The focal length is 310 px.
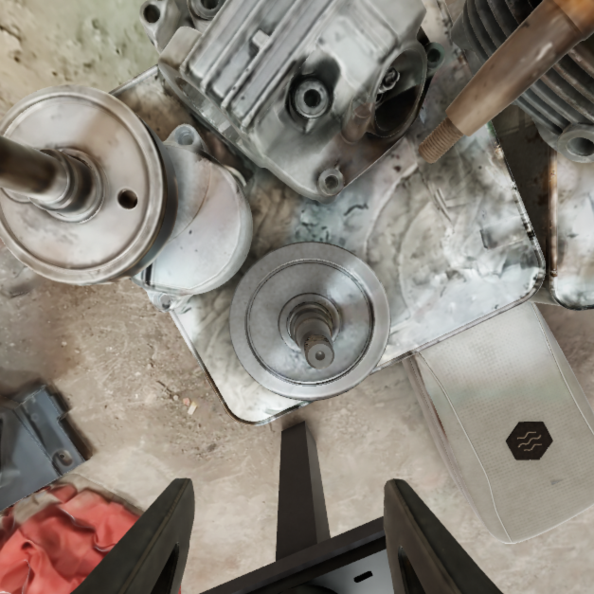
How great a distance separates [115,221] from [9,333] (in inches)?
19.05

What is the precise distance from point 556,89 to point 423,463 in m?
0.520

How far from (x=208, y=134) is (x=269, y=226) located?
0.070 metres

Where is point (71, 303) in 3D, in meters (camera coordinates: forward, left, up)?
(0.467, 0.351, -0.015)

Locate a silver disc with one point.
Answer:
[87, 168]

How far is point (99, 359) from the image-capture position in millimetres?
475

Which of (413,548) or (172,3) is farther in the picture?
(172,3)

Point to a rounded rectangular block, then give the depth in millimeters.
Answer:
(528,449), 391 millimeters

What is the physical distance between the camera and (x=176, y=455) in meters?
0.492

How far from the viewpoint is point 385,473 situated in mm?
504

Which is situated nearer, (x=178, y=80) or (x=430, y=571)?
(x=430, y=571)

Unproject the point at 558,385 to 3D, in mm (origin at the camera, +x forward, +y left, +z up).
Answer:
(388, -317, -112)

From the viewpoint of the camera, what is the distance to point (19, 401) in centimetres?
47.7

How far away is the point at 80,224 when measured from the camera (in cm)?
15.8

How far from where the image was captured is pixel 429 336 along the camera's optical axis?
0.220 meters

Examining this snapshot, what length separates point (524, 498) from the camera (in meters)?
0.399

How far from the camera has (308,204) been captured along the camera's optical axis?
0.210m

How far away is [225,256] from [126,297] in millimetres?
365

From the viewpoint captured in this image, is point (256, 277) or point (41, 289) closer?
point (256, 277)
